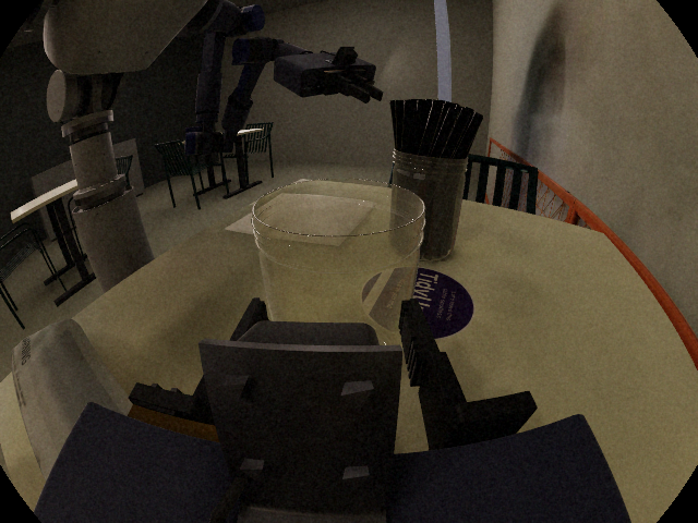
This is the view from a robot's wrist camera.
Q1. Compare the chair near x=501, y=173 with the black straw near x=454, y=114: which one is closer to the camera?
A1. black straw

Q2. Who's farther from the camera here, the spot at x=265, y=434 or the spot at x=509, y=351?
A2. spot at x=509, y=351

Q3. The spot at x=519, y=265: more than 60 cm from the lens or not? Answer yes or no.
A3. No

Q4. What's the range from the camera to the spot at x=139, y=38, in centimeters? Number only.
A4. 27.1

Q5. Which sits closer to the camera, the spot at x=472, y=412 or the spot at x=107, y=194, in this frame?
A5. spot at x=472, y=412

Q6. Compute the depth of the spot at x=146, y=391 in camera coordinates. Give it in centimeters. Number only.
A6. 6.1

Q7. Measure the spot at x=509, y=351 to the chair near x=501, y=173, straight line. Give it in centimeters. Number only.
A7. 78.3

